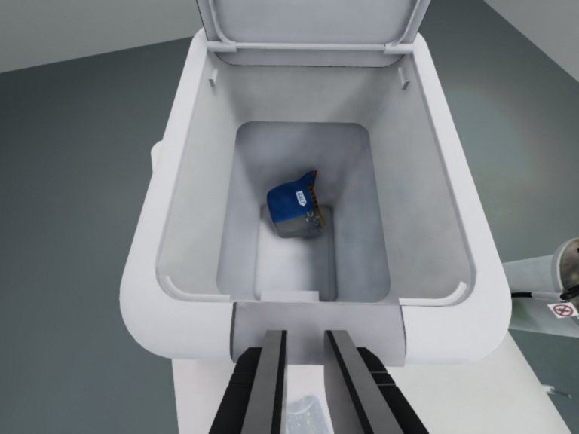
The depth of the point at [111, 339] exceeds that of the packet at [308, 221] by 0.65 m.
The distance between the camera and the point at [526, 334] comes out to 1.05 m.
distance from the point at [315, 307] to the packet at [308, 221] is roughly 0.30 m
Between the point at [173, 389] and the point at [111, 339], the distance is 0.40 m.
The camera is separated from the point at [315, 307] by 0.09 m.
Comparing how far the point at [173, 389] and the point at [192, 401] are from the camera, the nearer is the point at [192, 401].
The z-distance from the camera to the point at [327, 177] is 0.38 m.
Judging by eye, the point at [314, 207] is 0.38 m from the camera.
